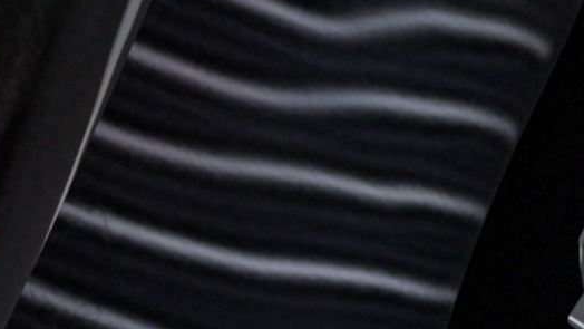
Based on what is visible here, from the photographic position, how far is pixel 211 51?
597 millimetres

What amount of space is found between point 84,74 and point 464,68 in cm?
17.5

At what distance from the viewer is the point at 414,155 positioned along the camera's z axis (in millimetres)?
594

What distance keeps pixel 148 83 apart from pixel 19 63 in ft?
0.581

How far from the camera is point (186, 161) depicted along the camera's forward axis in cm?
59.4

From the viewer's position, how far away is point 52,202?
437mm

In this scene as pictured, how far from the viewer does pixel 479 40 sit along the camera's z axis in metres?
0.598

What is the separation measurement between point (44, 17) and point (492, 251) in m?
0.210

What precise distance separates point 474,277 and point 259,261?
4.7cm

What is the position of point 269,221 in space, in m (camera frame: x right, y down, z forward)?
(-0.004, 0.010, 0.592)

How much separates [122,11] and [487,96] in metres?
0.170

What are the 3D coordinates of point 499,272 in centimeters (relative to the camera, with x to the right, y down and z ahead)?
(3.8, 2.0, 61.7)

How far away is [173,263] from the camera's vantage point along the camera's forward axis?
59.2cm

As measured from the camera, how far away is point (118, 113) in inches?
23.46

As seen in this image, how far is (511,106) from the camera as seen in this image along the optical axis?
0.601 metres

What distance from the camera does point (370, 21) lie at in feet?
1.961

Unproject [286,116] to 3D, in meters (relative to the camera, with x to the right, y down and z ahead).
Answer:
(-0.001, -0.008, 0.595)

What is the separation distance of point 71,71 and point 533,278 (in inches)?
8.08
